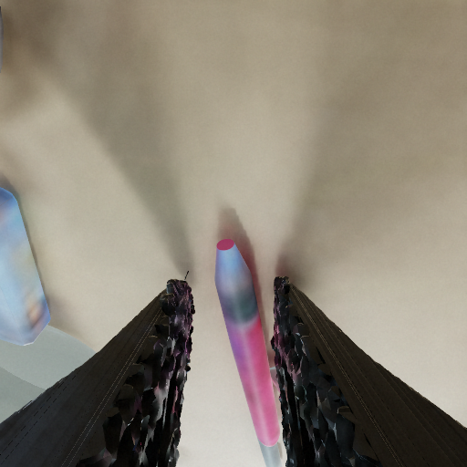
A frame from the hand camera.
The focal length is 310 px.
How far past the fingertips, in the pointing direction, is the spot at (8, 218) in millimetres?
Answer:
7 mm
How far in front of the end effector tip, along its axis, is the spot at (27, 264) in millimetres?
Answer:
11 mm
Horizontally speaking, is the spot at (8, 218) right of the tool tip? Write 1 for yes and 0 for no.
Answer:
0
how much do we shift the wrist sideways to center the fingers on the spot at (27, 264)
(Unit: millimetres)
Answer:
Left: 59 mm
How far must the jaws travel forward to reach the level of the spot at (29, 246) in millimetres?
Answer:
12 mm
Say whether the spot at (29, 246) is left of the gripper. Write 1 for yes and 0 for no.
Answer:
1
